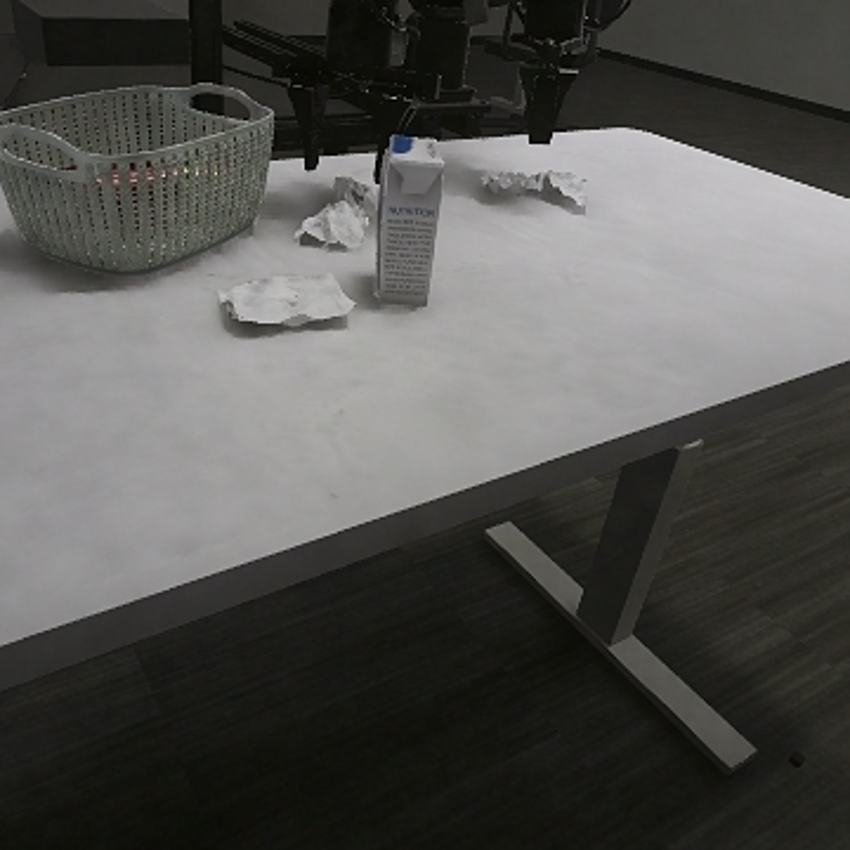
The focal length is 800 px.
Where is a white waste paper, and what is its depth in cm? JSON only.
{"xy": [291, 289], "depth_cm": 57.7}
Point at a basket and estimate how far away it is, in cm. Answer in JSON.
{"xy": [36, 201], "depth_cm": 57.4}
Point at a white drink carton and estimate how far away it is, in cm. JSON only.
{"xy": [416, 178], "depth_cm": 54.1}
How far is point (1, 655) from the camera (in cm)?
31.0
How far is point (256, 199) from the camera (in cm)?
68.2
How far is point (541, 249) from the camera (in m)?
0.72
